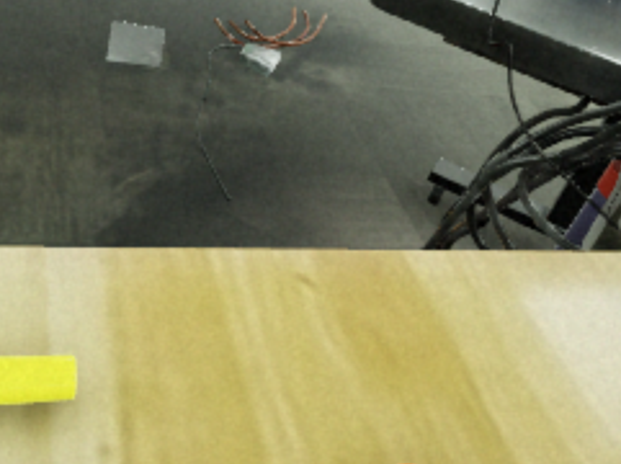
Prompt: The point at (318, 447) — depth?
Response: 15 centimetres

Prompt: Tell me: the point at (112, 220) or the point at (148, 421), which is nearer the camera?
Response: The point at (148, 421)

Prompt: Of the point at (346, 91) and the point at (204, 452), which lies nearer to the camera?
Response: The point at (204, 452)

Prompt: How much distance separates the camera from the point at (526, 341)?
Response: 19 centimetres

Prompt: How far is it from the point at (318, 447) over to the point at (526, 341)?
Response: 7 centimetres

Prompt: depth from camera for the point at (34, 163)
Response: 137 centimetres

